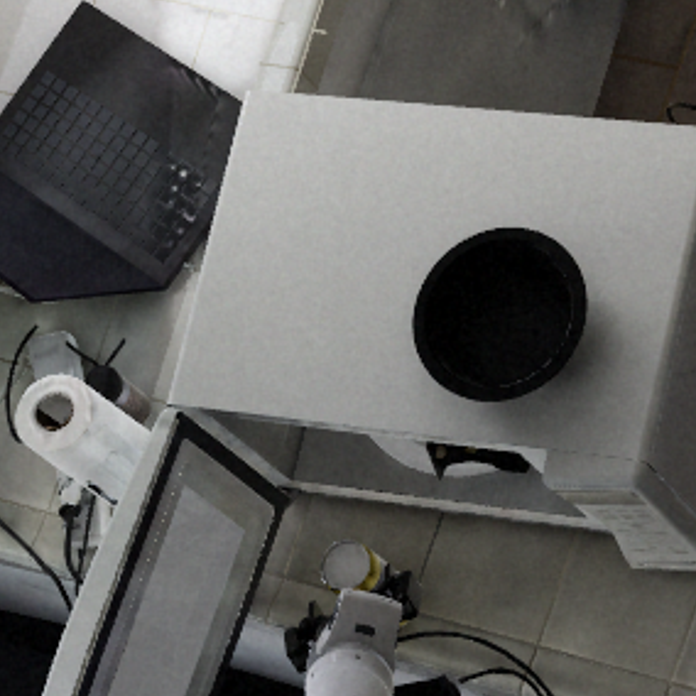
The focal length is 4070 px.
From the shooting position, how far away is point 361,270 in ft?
13.533

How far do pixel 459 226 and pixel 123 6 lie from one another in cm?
77.5

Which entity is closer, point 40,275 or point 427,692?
point 427,692

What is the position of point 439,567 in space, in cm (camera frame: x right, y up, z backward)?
(9.8, -23.3, -432.9)

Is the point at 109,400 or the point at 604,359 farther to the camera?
the point at 109,400

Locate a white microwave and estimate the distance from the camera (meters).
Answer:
[687,373], 4.017 meters

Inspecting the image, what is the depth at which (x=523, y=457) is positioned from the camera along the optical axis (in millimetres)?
4230

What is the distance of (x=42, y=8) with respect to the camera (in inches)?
187.51

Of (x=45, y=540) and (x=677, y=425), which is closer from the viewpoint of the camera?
(x=677, y=425)

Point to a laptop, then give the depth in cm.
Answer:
(109, 138), 464.2 cm

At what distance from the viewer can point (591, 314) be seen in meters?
4.012

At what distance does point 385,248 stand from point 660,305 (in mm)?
305

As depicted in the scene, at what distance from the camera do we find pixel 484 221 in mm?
4092

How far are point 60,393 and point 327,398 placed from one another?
0.316m

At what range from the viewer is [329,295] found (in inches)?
162.58

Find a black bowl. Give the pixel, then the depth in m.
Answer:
[491,317], 4.050 m

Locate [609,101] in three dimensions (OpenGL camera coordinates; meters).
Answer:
(0.354, 0.334, -5.527)

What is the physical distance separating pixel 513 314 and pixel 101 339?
2.284 ft

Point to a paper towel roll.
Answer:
[82, 452]

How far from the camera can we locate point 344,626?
4017mm

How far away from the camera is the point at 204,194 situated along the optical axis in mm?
4574
